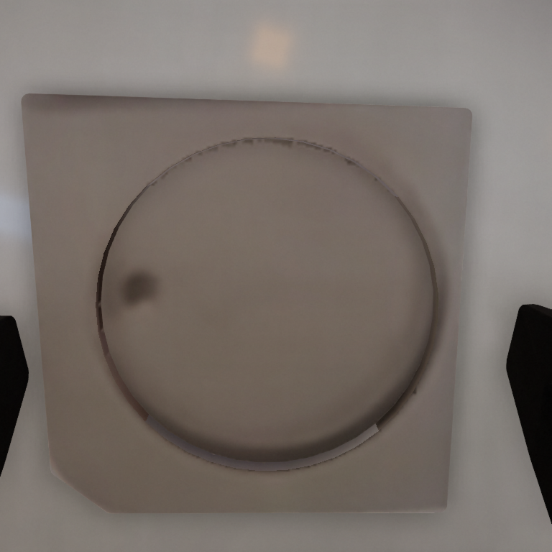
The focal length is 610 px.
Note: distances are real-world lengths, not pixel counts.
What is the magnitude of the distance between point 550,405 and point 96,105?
9.0 cm

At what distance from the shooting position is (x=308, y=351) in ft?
0.381

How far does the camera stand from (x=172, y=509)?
0.388 feet

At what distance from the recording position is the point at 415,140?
0.106 m

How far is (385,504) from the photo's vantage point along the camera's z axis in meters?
0.119

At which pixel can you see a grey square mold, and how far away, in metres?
(328, 386), 0.118 metres

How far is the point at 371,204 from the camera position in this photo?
0.365 ft

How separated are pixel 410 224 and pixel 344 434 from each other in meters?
0.043

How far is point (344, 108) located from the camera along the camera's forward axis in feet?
0.343

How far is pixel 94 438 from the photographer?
115mm

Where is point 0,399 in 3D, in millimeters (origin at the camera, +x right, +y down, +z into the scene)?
(-46, 21, 102)

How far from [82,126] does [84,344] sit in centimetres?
3.9

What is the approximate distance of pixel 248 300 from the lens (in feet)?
0.375

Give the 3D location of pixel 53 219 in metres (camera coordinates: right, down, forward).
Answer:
(-0.039, -0.010, 0.108)

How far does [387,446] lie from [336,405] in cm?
1.2
